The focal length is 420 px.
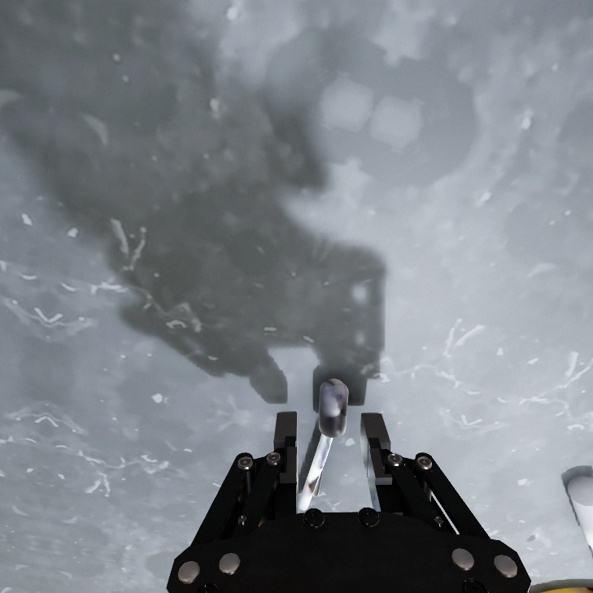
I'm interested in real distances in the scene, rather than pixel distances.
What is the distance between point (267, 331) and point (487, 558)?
10.1 cm

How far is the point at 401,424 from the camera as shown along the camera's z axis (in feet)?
0.632

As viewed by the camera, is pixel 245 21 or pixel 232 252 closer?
pixel 245 21

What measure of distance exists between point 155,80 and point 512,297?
0.143 m

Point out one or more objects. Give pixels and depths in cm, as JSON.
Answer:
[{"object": "slim screwdriver", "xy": [335, 419], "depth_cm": 17.3}]

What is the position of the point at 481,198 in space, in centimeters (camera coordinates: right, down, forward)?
(6.2, -3.3, 13.9)

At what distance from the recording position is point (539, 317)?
0.532 feet

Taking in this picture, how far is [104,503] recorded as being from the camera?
22.6cm

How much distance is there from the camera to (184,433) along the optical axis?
19.8 cm

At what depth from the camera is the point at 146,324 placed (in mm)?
167

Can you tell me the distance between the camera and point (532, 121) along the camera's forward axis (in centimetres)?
12.7

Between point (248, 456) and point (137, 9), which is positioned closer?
point (137, 9)

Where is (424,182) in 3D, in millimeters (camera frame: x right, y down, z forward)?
(42, -37, 137)

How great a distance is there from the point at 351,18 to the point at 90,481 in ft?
0.764

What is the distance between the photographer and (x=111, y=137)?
0.131 meters

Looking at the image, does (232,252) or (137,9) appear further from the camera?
(232,252)

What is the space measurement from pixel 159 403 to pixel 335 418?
79 mm

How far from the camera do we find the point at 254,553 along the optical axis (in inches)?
4.38
